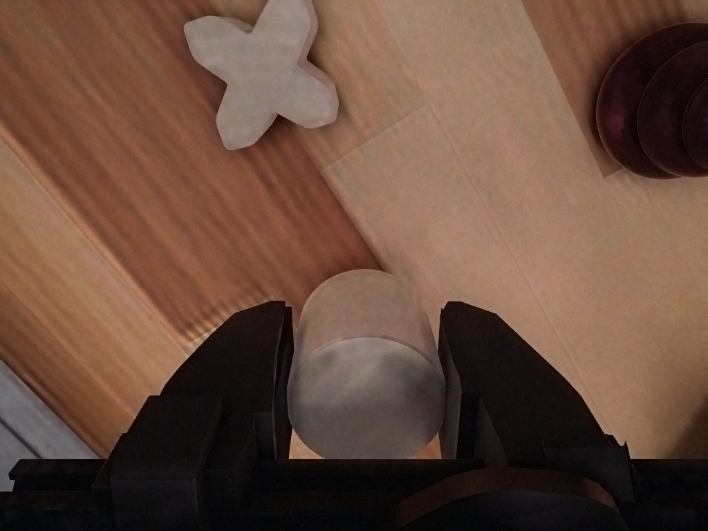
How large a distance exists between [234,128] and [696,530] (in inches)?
3.96

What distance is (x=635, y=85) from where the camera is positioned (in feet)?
0.40

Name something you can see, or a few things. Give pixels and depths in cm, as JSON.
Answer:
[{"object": "pale wooden cylinder", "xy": [337, 407], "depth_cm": 10.0}, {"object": "pale cross-shaped block", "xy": [267, 81], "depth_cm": 11.0}]

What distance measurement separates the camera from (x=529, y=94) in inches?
5.31

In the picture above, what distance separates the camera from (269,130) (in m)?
0.14

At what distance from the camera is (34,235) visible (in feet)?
0.48

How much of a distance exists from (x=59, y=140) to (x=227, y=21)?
5.9 cm

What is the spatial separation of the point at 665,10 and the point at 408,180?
69 mm

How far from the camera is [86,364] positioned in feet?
0.53

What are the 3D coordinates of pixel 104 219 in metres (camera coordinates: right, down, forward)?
(-0.064, -0.012, 0.146)

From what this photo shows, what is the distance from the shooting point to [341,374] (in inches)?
3.85

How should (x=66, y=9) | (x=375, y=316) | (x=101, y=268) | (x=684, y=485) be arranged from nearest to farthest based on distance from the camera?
1. (x=684, y=485)
2. (x=375, y=316)
3. (x=66, y=9)
4. (x=101, y=268)

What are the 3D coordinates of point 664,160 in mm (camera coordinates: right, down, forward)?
(65, -22, 118)

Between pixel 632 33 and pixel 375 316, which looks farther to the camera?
pixel 632 33

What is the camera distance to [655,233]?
0.487 feet

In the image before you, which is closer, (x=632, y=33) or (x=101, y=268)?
(x=632, y=33)

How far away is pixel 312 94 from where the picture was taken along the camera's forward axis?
11.1 cm

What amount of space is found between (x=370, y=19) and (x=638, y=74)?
60 millimetres
